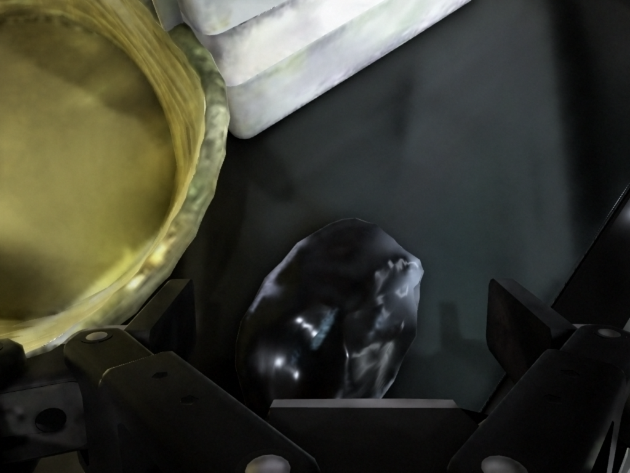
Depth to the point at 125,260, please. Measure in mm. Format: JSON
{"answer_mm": 192}

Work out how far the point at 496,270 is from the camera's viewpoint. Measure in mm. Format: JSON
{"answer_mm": 197}

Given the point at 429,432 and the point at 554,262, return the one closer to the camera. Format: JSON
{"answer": "point at 429,432"}

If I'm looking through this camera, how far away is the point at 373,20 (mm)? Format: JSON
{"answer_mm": 202}

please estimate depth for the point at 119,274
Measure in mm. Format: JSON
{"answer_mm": 190}

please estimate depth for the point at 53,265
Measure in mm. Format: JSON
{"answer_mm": 191}

